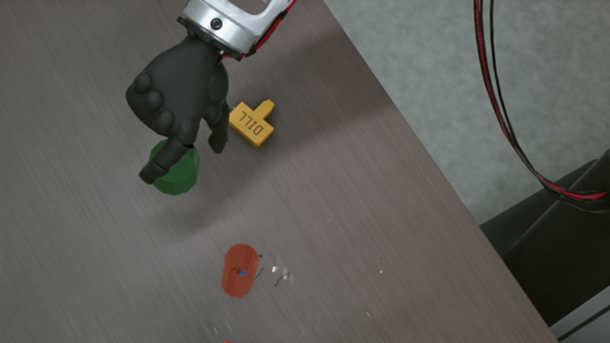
Operator: What is the true 3D distance from the spot at pixel (493, 127) to the dill marker near (249, 123)? No need to be exact.
Robot: approx. 1.0 meters
Operator: What's the 3D distance the spot at pixel (561, 136) to the spot at pixel (68, 323)? No need to be exact.
Robot: approx. 1.3 meters
Operator: Please identify which of the spot at pixel (561, 136) and the dill marker near (249, 123) is nearest the camera.
Robot: the dill marker near (249, 123)
Operator: what is distance of the spot at pixel (68, 323) to the camera
No need to be exact.
Robot: approx. 1.2 meters
Operator: Give the depth of the spot at pixel (582, 43) relative to the camera. No need to be exact.
Robot: approx. 2.3 meters
Operator: What's the distance to the spot at pixel (229, 225) from the camera position? No need to be exact.
Robot: approx. 1.3 meters
Operator: Of the spot at pixel (587, 139) and the spot at pixel (306, 55), which one is farther from the camera?
Robot: the spot at pixel (587, 139)
